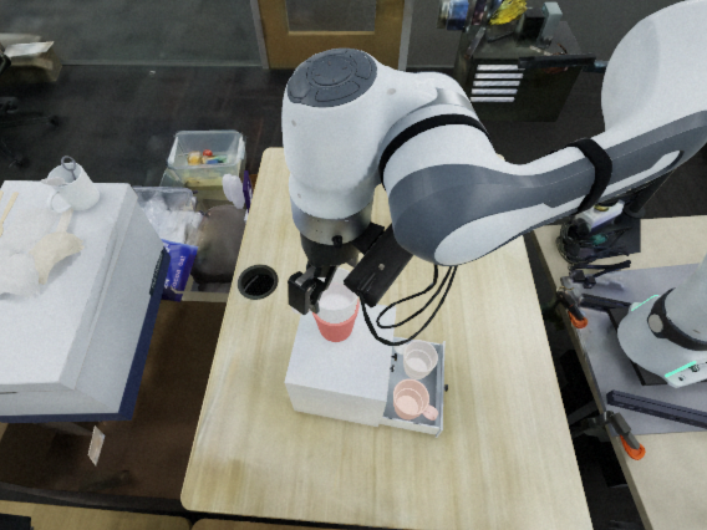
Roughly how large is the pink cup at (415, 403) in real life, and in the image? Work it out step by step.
True size ≈ 6.5 cm
Edges: (415, 379), (415, 417)
Size in the image = 417 - 379 = 38 px
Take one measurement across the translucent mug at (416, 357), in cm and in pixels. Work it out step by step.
True size ≈ 6.6 cm
Edges: (403, 364), (435, 349)
Size in the image = √((435 - 403)² + (364 - 349)²) = 35 px
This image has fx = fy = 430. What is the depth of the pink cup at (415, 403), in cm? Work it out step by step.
Distance = focal length × true size / size in the image = 430 × 6.5 / 38 = 73.6 cm
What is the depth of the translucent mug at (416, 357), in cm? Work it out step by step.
Distance = focal length × true size / size in the image = 430 × 6.6 / 35 = 81.1 cm
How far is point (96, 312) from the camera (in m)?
0.85
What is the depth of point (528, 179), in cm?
31.3
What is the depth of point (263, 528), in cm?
84.3
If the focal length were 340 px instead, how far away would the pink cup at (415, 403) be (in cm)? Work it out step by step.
Distance = focal length × true size / size in the image = 340 × 6.5 / 38 = 58.2 cm
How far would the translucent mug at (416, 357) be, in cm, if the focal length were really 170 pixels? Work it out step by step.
Distance = focal length × true size / size in the image = 170 × 6.6 / 35 = 32.1 cm
